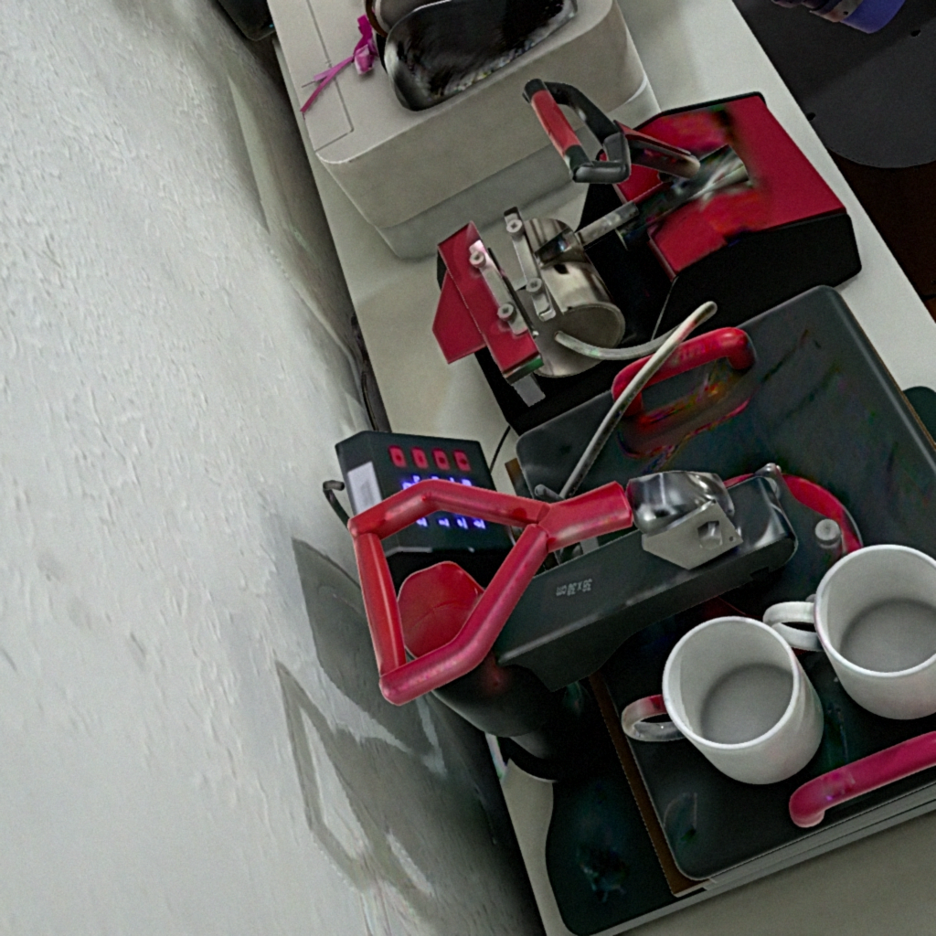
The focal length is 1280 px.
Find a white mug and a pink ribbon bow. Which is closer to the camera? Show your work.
White mug: pixel (710, 669), depth ≈ 83.3 cm
Pink ribbon bow: pixel (364, 53), depth ≈ 123.5 cm
Depths: 83.3 < 123.5
Answer: white mug
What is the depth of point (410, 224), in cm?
130.5
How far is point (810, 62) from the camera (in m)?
1.612
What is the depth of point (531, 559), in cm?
74.1
